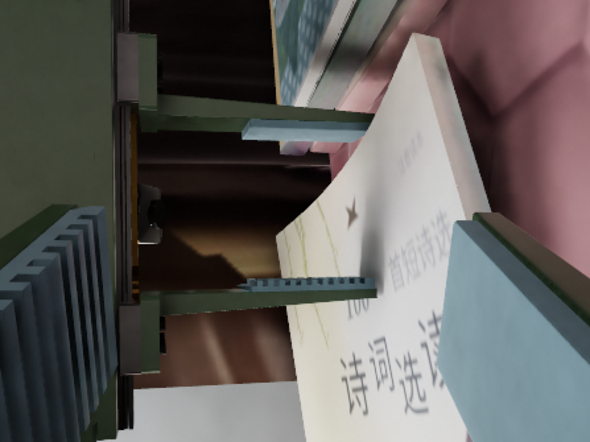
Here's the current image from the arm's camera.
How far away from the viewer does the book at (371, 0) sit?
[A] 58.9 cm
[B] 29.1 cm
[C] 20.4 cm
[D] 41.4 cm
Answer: [C] 20.4 cm
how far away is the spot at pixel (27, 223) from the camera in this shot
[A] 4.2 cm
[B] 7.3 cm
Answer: [B] 7.3 cm
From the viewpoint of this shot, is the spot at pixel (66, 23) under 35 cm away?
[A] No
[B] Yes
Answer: [B] Yes
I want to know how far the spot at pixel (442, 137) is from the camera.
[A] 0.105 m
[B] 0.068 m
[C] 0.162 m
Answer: [C] 0.162 m
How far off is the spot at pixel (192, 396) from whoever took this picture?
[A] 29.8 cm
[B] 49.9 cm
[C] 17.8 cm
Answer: [B] 49.9 cm
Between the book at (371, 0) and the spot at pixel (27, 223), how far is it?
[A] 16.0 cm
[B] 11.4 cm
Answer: [A] 16.0 cm
